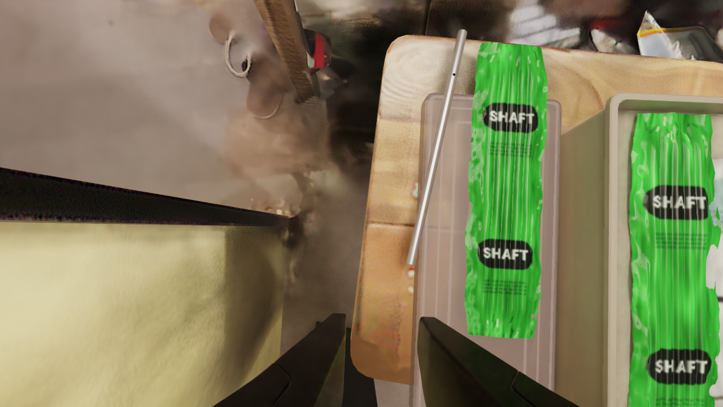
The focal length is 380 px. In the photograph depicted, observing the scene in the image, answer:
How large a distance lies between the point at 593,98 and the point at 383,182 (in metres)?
0.211

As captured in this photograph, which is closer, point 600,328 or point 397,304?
point 600,328

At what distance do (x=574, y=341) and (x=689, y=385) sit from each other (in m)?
0.073

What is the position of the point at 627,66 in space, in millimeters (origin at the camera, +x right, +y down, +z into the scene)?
(250, -128, 360)

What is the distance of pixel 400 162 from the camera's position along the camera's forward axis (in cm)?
35.0

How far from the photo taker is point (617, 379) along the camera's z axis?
277mm

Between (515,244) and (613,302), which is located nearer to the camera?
(613,302)

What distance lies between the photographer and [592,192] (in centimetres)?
29.2

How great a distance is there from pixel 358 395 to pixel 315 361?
65.8 centimetres

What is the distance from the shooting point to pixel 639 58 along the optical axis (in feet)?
1.182

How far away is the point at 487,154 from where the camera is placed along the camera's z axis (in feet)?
1.062

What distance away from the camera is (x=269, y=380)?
0.064 m

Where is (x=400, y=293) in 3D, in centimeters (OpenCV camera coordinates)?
(3.5, 8.1, 34.6)

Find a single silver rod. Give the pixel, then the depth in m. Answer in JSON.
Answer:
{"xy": [429, 181], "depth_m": 0.320}

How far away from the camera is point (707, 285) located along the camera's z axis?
27.7 centimetres

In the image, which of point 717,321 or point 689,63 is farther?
point 689,63

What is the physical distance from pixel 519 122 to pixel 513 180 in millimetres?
49

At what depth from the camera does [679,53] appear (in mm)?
832
